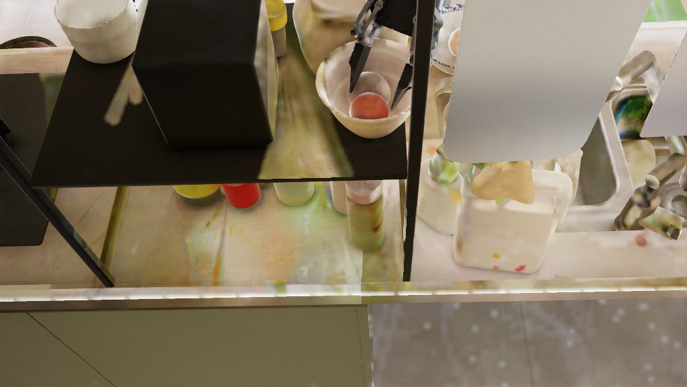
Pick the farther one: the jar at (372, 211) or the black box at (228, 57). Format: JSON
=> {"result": "jar"}
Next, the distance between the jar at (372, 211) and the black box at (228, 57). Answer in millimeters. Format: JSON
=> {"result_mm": 362}
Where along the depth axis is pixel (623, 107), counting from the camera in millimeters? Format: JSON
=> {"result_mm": 1324}
